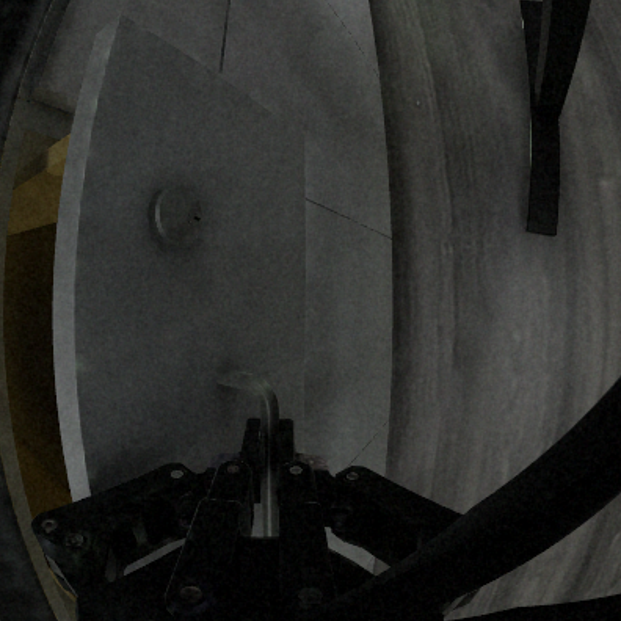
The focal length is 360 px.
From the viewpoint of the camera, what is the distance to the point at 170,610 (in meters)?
0.056

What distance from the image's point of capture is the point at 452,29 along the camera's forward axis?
0.723m

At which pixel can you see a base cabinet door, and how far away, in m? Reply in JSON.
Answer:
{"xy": [311, 44], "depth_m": 0.413}

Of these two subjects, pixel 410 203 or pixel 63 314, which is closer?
pixel 63 314

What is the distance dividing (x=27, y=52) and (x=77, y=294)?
0.145m

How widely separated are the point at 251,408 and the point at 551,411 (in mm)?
816

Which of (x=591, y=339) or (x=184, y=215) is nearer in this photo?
(x=184, y=215)

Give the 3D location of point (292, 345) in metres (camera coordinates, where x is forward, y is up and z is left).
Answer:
(0.220, -0.022, 0.011)

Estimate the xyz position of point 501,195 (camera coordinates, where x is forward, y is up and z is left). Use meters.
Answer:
(0.734, 0.247, -0.450)

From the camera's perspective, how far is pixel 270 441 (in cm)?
14.8

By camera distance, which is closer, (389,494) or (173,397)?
(389,494)

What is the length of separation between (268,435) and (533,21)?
100.7 cm

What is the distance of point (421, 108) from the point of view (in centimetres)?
79.9

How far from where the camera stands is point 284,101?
1.173 feet

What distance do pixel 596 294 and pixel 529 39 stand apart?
0.614m

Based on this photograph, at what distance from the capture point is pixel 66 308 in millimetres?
99

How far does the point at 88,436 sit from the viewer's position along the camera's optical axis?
0.102 m

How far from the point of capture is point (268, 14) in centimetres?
31.6
